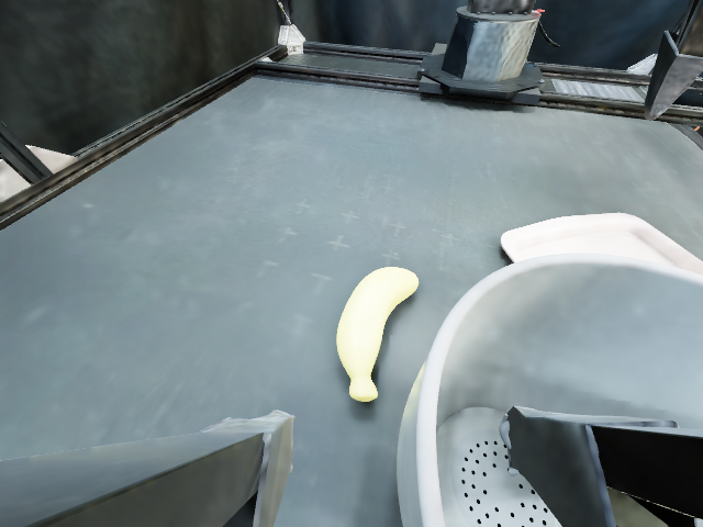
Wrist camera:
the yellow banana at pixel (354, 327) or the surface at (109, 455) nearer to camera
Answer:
surface at (109, 455)
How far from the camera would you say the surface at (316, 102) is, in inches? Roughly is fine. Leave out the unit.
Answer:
17
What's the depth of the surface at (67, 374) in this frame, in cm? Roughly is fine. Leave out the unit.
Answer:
17
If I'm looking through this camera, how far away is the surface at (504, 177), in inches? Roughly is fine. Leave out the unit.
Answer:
12
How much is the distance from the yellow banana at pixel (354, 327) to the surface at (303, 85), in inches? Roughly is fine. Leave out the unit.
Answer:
20
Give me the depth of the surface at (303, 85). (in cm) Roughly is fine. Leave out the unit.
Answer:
50
